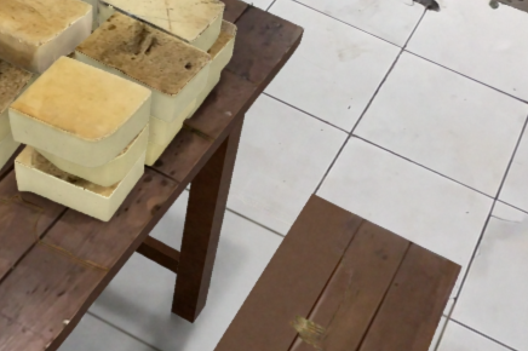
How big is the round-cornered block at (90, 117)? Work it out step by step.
Physical size ≈ 13.5 cm
Opposite edges: (23, 91), (136, 135)
Apparent size = √((136 − 23)² + (135 − 91)²) = 121 px
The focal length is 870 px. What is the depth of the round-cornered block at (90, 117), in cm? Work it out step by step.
Depth = focal length × physical size / apparent size = 870 × 13.5 / 121 = 97.1 cm
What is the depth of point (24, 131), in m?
0.971
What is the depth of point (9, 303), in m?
0.963
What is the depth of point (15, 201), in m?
1.054
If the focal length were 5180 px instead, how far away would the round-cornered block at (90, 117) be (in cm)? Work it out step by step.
Depth = focal length × physical size / apparent size = 5180 × 13.5 / 121 = 577.9 cm
